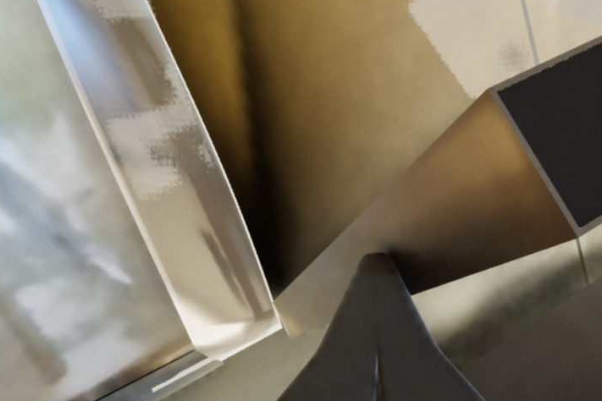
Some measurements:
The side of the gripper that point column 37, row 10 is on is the left.
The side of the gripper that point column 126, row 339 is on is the left.
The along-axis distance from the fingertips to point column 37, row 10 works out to 9.2 centimeters.
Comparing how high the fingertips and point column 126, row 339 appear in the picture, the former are higher.
